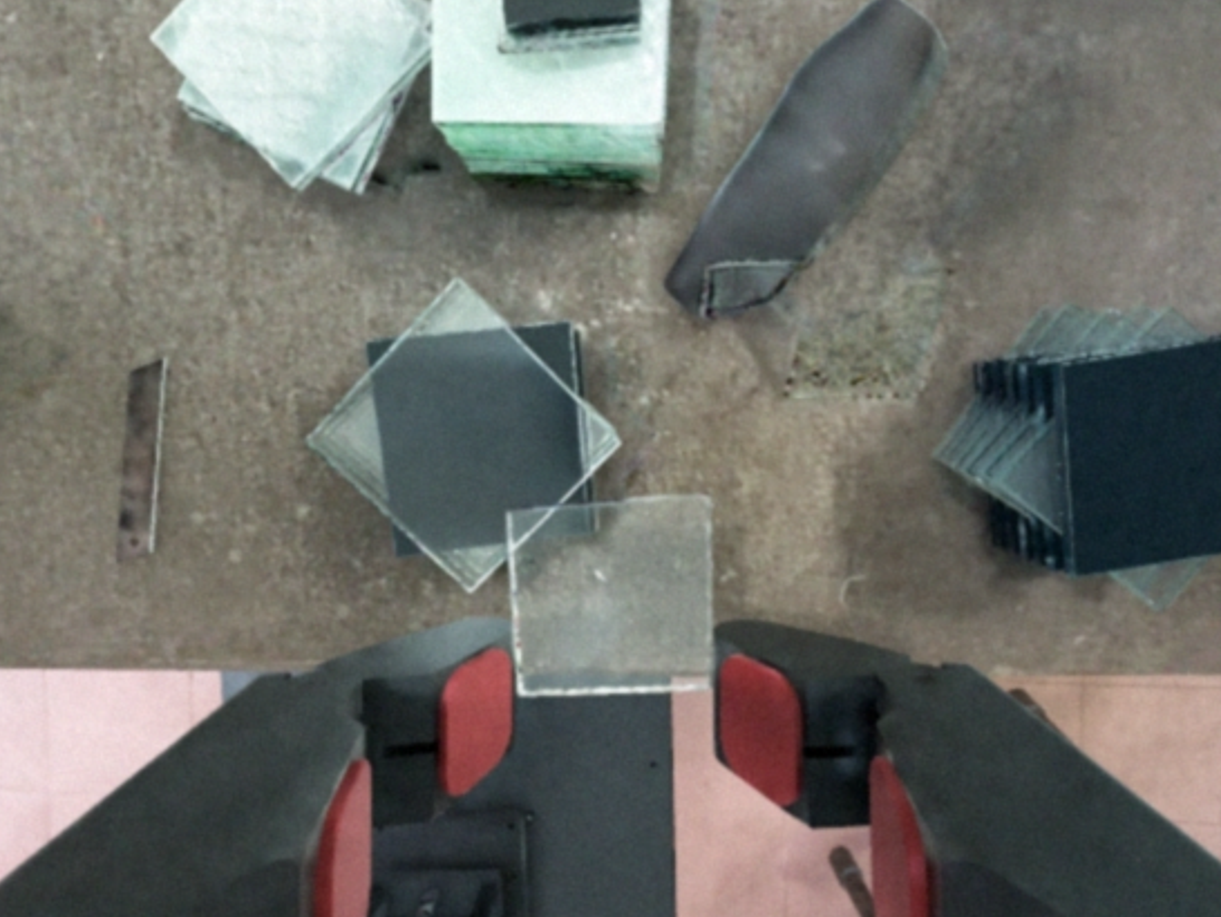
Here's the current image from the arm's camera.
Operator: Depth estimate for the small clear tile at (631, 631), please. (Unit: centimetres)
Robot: Depth: 16.9 centimetres.
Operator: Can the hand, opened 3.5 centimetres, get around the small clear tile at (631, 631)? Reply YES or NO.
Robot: NO
